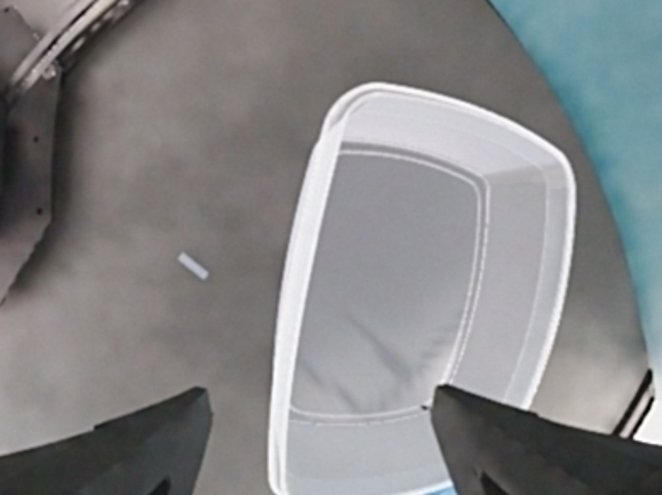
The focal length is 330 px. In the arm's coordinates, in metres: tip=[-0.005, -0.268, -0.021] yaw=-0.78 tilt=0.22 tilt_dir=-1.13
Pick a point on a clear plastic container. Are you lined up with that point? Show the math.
Clear plastic container: pixel (479, 194)
Going straight down, the gripper lands at: (291, 353)
Offset right in the picture ≈ 0.142 m
Offset up in the picture ≈ 0.059 m
Picture right, in the arm's axes = (cos(yaw), sin(yaw)) = (cos(-0.78), sin(-0.78)) = (0.711, -0.703)
Picture up, in the arm's axes = (-sin(yaw), cos(yaw)) = (0.703, 0.711)
Move = offset right × picture right + offset up × picture up = 0.142 × (0.711, -0.703) + 0.059 × (0.703, 0.711) = (0.142, -0.058) m
New position = tip + move = (-0.005, -0.268) + (0.142, -0.058) = (0.137, -0.326) m
Distance to move = √(0.142² + (-0.058)²) = 0.153 m
Lined up (within 0.02 m)? 0.153 ≥ 0.02, so no
